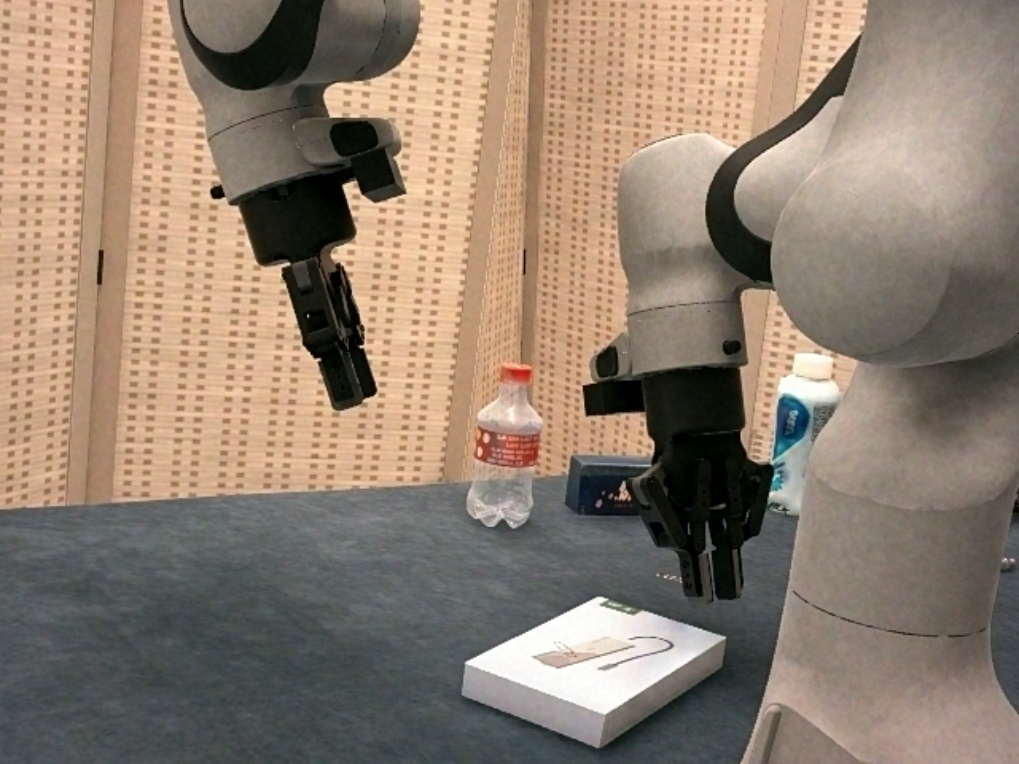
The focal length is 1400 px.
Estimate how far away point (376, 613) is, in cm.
107.5
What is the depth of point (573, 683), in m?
0.92
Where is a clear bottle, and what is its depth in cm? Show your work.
Location: (507, 498)
Edges: (497, 523), (513, 385)
Span in pixels = √((513 − 497)² + (523 − 385)²) = 139 px
Physical span ≈ 13.1 cm
Depth = focal length × physical span / span in pixels = 1400 × 13.1 / 139 = 131.9 cm
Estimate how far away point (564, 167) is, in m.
2.31
